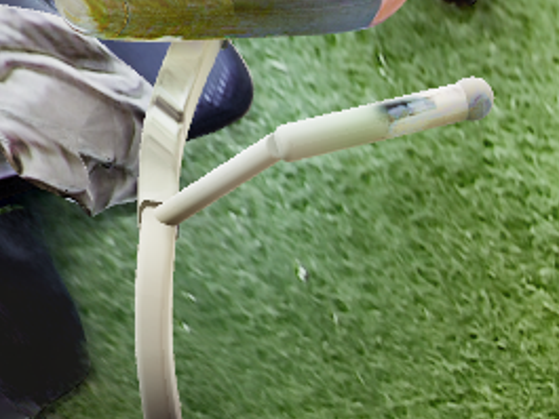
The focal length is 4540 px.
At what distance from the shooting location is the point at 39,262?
15.928 ft

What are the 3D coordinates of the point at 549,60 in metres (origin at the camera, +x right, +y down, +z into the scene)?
(0.301, -0.167, 5.072)

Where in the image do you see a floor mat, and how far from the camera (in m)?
[3,306], 4.810 m

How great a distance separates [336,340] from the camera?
4787mm

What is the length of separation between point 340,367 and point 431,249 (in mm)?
195

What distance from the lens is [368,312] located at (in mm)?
4813

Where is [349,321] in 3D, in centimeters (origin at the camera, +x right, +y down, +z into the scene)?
(7.4, 11.8, 480.5)

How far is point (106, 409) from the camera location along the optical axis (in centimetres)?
472.0

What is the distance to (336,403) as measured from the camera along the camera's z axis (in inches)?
186.09

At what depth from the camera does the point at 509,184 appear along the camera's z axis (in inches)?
194.55

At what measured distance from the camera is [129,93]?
16.164 ft

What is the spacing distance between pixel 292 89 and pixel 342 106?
0.202ft

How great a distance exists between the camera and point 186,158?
496.4 cm

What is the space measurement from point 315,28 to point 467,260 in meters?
0.413

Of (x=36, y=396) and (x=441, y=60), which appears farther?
(x=441, y=60)

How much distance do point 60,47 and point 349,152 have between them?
33.7 cm
